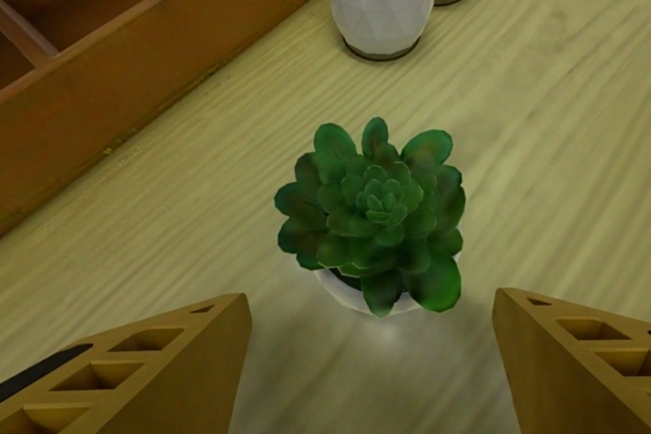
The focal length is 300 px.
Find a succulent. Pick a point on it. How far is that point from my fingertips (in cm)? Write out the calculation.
Where the fingertips would meet: at (371, 301), depth ≈ 9.3 cm
Succulent: at (358, 234), depth ≈ 8.1 cm
Ahead = object depth - fingertip depth = 8.1 - 9.3 = -1.2 cm
Right of the fingertips ≈ -0.4 cm
Down from the fingertips ≈ -2.2 cm
Distance = sqrt(ahead^2 + right^2 + down^2) = sqrt((-1.2)^2 + (-0.4)^2 + (-2.2)^2) = 2.5 cm
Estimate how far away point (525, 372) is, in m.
0.074
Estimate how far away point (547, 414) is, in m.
0.064
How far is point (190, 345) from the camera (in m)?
0.062
